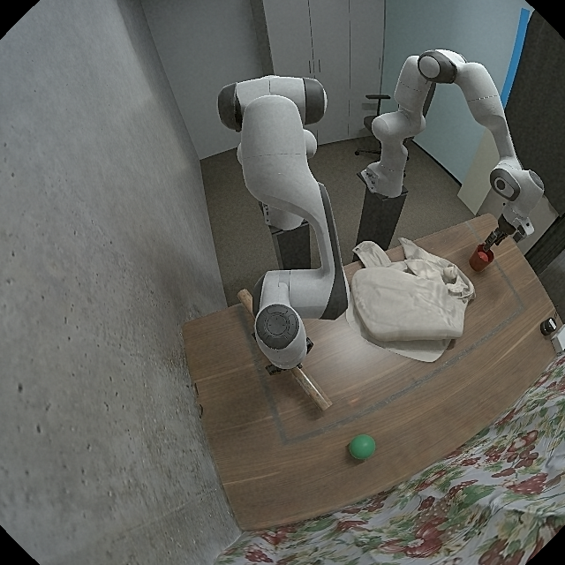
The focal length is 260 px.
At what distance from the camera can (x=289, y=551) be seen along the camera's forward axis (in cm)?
36.6

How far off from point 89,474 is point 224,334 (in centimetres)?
61.7

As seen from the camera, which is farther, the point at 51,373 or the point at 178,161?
the point at 178,161

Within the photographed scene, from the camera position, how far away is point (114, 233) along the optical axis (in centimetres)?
56.3

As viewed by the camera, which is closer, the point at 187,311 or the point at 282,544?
the point at 282,544

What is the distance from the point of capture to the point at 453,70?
408 mm

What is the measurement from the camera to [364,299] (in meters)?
0.769

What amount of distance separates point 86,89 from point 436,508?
139.7 cm

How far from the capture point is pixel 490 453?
0.407 m

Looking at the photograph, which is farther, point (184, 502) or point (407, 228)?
point (407, 228)

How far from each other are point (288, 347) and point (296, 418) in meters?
0.404

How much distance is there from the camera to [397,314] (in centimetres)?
70.2

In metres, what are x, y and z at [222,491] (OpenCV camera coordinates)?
(-0.180, 0.631, 0.580)

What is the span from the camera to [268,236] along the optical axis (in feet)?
6.962

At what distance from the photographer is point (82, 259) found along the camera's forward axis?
0.406 m

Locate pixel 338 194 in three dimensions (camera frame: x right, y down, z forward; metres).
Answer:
(0.528, -0.827, 2.281)

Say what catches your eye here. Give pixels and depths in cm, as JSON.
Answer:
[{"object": "red cup", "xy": [481, 263], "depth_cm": 76.6}, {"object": "green ball", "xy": [365, 448], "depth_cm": 54.5}, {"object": "off-white jacket", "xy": [425, 314], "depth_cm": 66.9}, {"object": "wrapping paper roll", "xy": [301, 375], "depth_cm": 65.3}]

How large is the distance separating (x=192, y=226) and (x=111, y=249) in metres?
1.047
